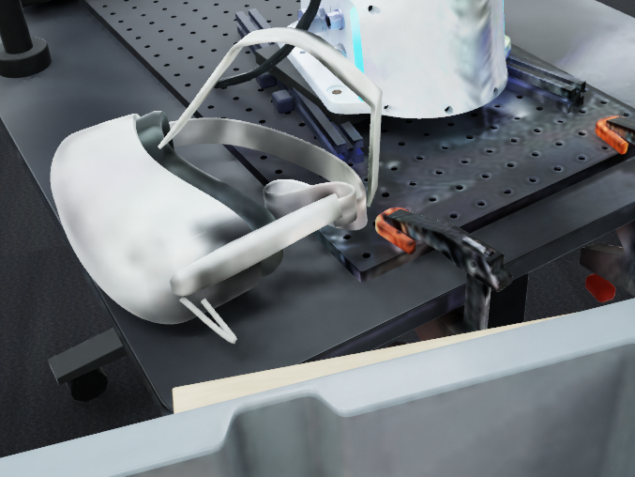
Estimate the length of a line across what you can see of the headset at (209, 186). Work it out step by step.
Real size ≈ 21.2 cm
Endpoints: (99, 286), (349, 61)
Size in the image = sqrt((349 - 99)^2 + (286 - 61)^2) = 336 px
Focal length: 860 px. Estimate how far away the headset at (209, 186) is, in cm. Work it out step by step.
Depth = focal length * real size / size in the image = 860 * 21.2 / 336 = 54.3 cm
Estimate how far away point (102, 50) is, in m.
0.904
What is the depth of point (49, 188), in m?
0.704
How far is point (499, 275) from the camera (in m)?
0.546
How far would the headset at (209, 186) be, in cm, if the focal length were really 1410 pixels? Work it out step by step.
Depth = focal length * real size / size in the image = 1410 * 21.2 / 336 = 89.0 cm
